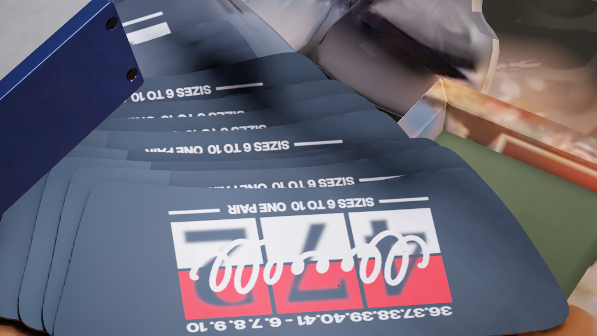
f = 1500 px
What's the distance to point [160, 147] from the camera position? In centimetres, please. Approximately 68.9 centimetres
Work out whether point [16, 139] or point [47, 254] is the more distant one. Point [47, 254]
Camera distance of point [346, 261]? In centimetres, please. Approximately 65.9 centimetres
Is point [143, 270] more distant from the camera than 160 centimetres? No
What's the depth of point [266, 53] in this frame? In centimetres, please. Approximately 77.1 centimetres
